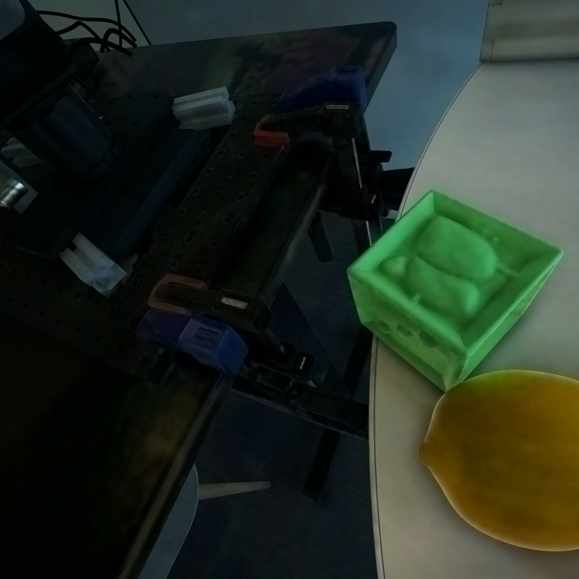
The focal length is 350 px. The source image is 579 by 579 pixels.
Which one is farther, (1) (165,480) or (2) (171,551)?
(2) (171,551)

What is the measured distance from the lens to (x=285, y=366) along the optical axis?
0.281 meters

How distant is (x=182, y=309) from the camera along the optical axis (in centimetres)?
24.9

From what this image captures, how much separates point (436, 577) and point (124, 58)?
2.391ft

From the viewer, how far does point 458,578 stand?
12.9 cm

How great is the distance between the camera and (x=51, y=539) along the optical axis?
8.44 inches

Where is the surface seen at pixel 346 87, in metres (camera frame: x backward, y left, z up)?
(-0.281, -0.046, 0.163)

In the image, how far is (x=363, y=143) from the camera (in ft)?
1.087

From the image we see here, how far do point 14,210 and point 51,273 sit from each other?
5.68 inches

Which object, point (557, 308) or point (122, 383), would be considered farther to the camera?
point (122, 383)

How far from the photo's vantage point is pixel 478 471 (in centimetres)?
10.3

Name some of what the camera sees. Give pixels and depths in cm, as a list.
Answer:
- green block (429, 296): 12.8 cm

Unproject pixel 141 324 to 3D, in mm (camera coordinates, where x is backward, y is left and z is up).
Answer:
(-234, 100, -23)

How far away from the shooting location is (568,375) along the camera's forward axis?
149 mm

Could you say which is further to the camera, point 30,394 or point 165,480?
point 30,394

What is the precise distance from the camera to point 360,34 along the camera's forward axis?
0.399 metres

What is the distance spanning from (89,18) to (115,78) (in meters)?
0.093

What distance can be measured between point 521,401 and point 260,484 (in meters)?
1.133
